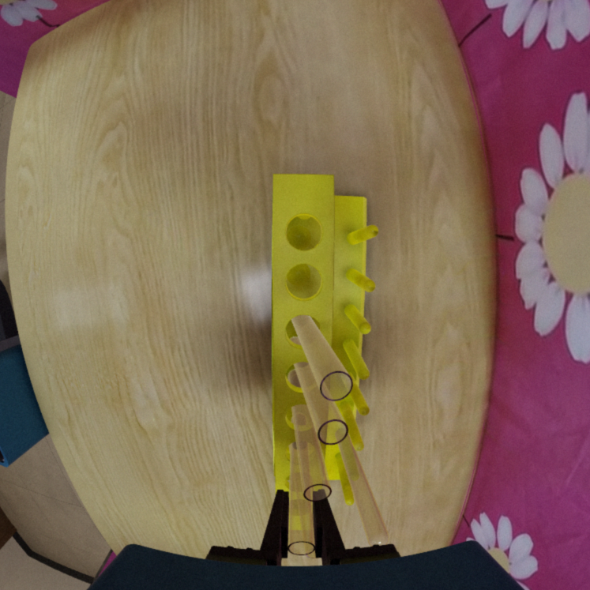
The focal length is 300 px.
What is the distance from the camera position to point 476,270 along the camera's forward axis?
0.274 metres

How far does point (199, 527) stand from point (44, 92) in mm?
636

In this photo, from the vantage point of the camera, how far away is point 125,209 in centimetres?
26.8

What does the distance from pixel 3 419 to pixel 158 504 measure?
0.239m

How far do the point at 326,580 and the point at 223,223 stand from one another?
0.879ft

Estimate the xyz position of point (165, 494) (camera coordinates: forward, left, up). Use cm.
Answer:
(31.8, 17.2, -26.5)

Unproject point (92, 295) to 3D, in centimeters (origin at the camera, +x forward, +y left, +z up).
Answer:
(28.1, 22.1, 0.0)

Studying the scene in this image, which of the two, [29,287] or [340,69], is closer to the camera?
[340,69]

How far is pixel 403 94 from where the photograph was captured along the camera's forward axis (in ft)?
0.817

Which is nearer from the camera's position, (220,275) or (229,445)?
(220,275)

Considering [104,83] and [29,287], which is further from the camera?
[29,287]

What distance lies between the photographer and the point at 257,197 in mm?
266

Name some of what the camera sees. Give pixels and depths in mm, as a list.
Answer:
- clear test tube (321,358): 140 mm

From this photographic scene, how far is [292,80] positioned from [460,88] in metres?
0.185

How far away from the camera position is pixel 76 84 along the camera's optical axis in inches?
9.60

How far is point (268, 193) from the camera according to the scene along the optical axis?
0.266m

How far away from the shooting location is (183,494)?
31.7cm

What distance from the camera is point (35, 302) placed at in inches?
11.14
